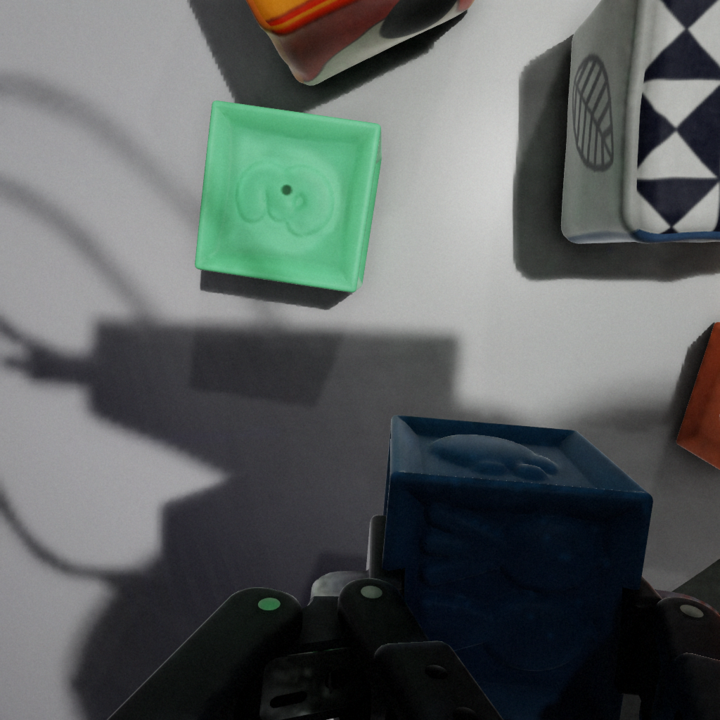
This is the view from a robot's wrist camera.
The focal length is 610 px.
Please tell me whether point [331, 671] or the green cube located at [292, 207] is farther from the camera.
The green cube located at [292, 207], by depth.
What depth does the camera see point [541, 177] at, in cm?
Point [541, 177] sits about 24.5 centimetres away.
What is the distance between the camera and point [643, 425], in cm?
The depth is 25.9 centimetres.
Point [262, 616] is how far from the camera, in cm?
About 10.5 centimetres.
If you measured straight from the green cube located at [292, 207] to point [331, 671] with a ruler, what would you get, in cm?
The distance is about 14.1 centimetres.
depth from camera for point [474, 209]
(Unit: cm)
Its depth is about 24.8 centimetres.
